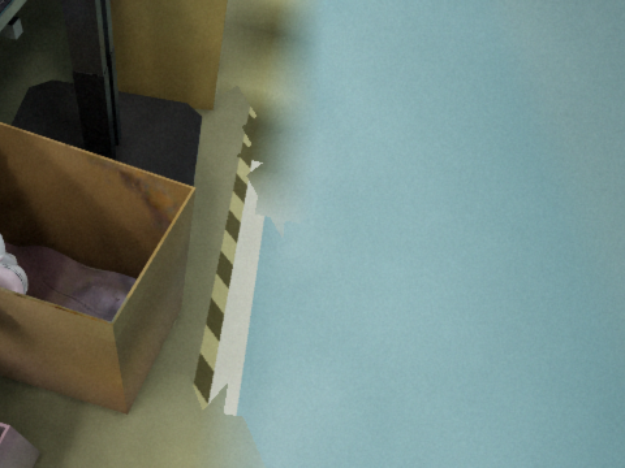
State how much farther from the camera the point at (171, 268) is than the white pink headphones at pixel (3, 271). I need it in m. 0.24 metres
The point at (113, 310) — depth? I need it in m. 1.26 metres
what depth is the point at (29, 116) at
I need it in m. 1.45 metres
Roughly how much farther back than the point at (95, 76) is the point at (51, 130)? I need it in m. 0.28 metres
